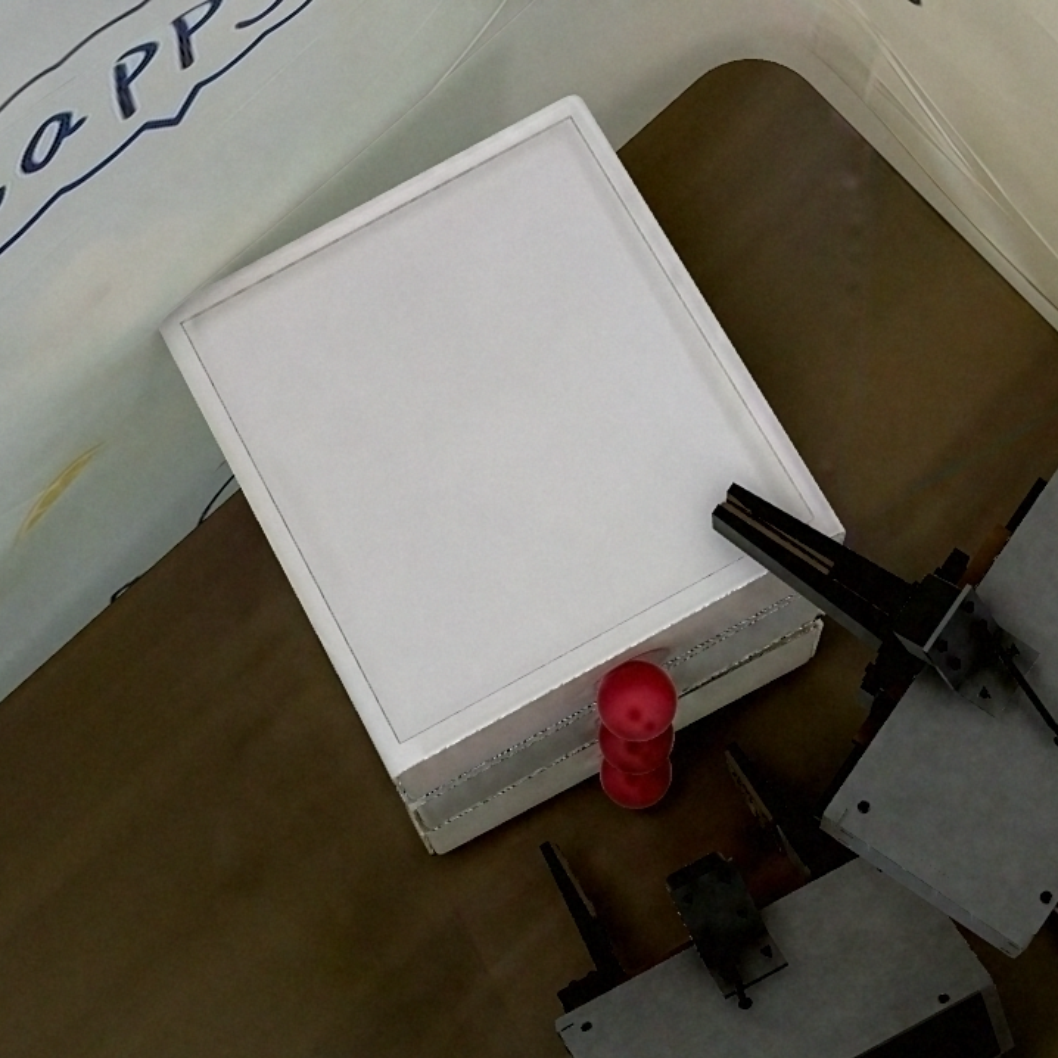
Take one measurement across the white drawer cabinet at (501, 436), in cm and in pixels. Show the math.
Physical size ≈ 24.0 cm
Edges: (374, 197), (670, 754)
Apparent size = √((670 - 374)² + (754 - 197)²) = 631 px
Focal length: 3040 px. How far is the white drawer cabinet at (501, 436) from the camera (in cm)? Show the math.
Distance = focal length × physical size / apparent size = 3040 × 24.0 / 631 = 115.6 cm
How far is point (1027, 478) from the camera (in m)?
1.323
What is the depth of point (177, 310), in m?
1.106
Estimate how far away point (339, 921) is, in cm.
129.7
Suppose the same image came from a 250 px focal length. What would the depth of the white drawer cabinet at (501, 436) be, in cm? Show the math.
Distance = focal length × physical size / apparent size = 250 × 24.0 / 631 = 9.5 cm
